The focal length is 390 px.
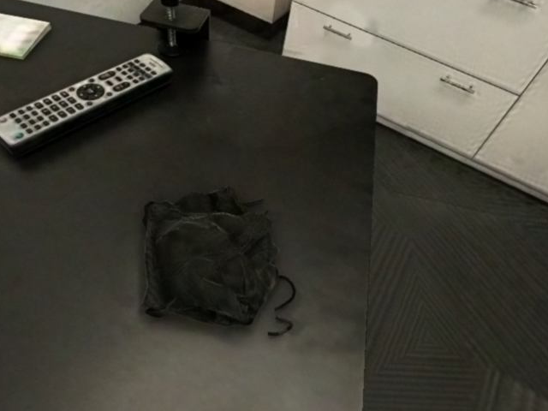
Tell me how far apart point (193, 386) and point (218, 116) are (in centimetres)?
29.8

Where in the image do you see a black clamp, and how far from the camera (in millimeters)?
[178,18], 504 millimeters

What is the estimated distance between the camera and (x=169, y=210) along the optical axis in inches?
13.97

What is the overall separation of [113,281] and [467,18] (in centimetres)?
150.4

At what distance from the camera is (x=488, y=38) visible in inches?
54.96

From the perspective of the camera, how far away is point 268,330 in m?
0.312

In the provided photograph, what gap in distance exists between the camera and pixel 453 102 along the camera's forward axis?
5.252ft

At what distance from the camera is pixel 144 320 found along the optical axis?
0.302m

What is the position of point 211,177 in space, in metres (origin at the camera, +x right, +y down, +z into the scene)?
(-0.064, -0.029, 0.403)

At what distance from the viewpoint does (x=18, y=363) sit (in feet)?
0.885

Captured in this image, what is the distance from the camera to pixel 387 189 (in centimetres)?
159.0

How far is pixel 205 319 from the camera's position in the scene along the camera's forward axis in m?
0.289

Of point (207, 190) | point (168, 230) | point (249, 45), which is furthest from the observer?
point (249, 45)

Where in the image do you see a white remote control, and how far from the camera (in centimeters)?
(89,104), 41.5 centimeters

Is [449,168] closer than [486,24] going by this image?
No

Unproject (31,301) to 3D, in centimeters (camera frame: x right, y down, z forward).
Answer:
(-19.0, 7.5, 29.8)

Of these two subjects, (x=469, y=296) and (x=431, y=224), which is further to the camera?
(x=431, y=224)

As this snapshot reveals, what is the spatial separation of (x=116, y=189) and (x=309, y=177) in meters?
0.196

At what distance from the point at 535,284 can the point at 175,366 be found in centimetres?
150.2

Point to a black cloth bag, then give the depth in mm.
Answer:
[227,287], 295 mm
